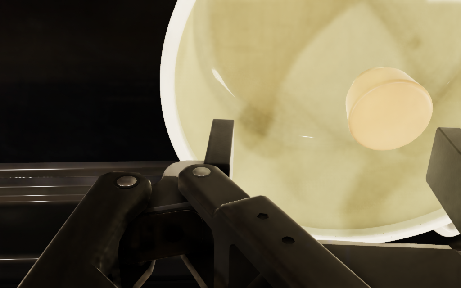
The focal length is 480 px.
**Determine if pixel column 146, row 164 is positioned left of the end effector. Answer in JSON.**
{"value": true}

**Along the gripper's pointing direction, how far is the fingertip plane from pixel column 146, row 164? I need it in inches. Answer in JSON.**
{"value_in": 9.3}

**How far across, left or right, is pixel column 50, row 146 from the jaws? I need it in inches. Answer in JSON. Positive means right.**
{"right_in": -8.3}

